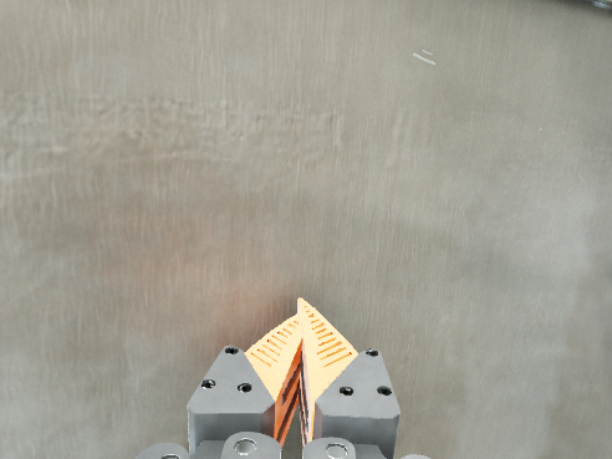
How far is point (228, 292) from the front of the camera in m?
0.183

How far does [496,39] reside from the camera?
9.23 inches

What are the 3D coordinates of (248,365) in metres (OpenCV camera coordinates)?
(-0.016, 0.039, 0.152)

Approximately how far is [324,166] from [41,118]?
93 millimetres

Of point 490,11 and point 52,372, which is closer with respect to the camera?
point 52,372

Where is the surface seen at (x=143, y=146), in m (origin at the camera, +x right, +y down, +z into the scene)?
(-0.046, -0.023, 0.154)

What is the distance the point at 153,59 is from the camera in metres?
0.150

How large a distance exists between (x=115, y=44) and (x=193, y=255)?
0.065 meters

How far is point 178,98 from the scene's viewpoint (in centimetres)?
15.7

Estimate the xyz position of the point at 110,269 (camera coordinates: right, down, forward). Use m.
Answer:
(-0.057, 0.012, 0.156)

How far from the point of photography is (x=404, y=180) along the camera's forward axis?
0.221 meters

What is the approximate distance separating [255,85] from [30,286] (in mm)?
88

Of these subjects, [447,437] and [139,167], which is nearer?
[139,167]

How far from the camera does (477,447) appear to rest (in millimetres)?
313

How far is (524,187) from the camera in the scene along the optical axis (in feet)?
0.903

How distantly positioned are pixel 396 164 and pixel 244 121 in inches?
2.83

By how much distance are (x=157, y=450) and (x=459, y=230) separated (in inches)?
6.89

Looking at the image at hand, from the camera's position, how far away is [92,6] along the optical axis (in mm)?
138

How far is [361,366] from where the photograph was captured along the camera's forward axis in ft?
0.503

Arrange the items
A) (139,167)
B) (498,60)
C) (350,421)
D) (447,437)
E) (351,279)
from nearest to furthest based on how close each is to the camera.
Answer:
(350,421) → (139,167) → (351,279) → (498,60) → (447,437)

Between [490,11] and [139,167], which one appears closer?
[139,167]

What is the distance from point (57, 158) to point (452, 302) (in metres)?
0.190

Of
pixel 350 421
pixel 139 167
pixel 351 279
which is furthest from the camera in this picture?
pixel 351 279
